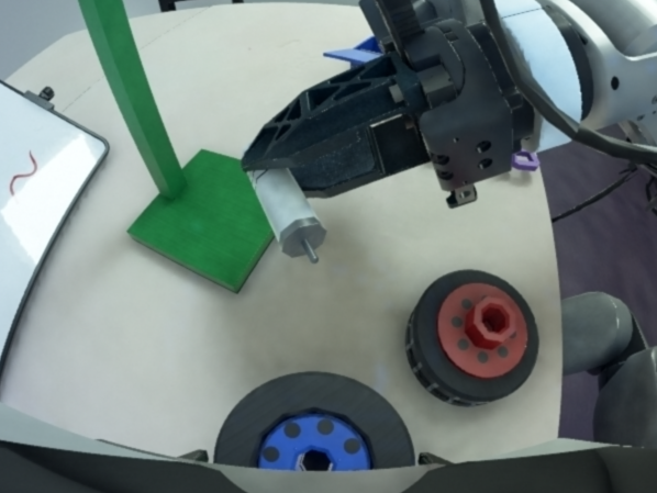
Seen from the camera, the surface at 62,168 lies at a depth of 217 millimeters.
From the viewpoint of this photo, the green stand near 197,236 is 195 millimeters away.
The estimated depth of the tyre near 438,374 from the camera is 137 millimeters.
The direct distance between the red hub near 480,325 and the green stand near 197,236 works out to 166 millimeters.
The 3D distance between the tyre near 438,374 and the surface at 225,368 comes to 107 millimeters.
The scene depth at the red hub near 480,325 is 134 millimeters.
